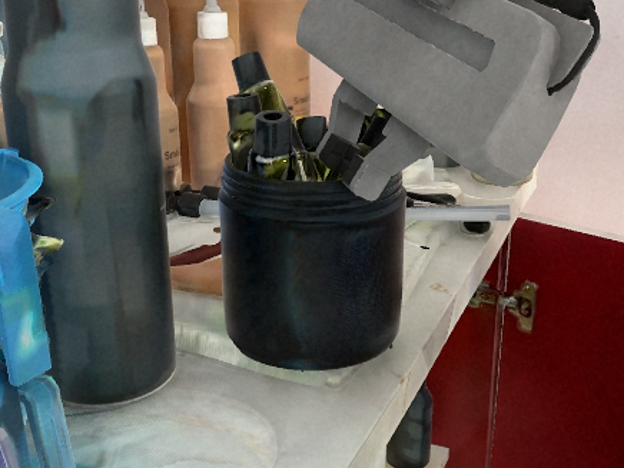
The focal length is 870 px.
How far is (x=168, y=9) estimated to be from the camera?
2.688ft

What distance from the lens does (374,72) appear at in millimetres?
459

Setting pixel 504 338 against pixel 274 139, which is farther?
pixel 504 338

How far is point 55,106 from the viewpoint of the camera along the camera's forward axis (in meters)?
0.436

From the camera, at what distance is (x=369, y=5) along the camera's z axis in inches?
19.14

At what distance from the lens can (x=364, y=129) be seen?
21.61 inches

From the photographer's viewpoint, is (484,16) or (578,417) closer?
(484,16)

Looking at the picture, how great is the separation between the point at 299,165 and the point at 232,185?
1.97 inches

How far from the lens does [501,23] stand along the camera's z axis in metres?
0.397

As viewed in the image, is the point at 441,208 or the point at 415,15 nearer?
the point at 415,15

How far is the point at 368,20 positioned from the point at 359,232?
11.7 centimetres

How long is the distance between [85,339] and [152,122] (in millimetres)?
126

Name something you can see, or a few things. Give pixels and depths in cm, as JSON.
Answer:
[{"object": "flat whitish slab", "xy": [209, 318], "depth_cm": 57.1}]

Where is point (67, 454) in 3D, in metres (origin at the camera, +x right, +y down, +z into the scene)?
(-0.116, 0.105, 0.413)

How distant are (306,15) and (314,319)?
7.23 inches

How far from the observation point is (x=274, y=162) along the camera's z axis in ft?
1.581

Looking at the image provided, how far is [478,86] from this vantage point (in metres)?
0.396

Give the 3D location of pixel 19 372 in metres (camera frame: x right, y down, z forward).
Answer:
(-0.125, 0.059, 0.370)
